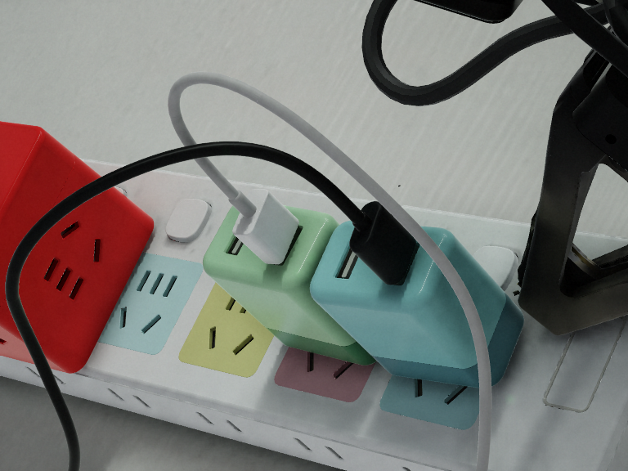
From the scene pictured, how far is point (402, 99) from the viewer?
0.446 meters

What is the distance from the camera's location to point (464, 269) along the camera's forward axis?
0.506m

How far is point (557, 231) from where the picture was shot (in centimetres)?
49.5

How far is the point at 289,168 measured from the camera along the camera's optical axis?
0.482m

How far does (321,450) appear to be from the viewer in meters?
0.566

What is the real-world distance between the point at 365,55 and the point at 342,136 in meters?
0.204

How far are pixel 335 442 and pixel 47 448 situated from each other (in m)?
0.144

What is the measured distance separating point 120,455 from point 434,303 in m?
0.176

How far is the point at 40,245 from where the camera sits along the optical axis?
1.979 ft

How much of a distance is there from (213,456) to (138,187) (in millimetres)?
102

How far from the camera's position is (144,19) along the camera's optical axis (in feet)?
2.482

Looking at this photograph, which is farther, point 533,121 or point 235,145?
point 533,121

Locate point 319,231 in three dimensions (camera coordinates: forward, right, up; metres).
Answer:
(0.528, 0.001, 0.001)

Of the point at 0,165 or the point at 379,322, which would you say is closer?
the point at 379,322

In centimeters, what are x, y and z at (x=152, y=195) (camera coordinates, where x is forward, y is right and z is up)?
(65.0, -5.5, 1.3)

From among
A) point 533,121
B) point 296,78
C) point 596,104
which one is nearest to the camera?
point 596,104

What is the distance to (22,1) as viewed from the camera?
81.2 cm

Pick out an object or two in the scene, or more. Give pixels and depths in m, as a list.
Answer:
- white usb connector (266,226): 0.520 m
- white charging cable (459,292): 0.478 m
- black usb cable (44,370): 0.539 m
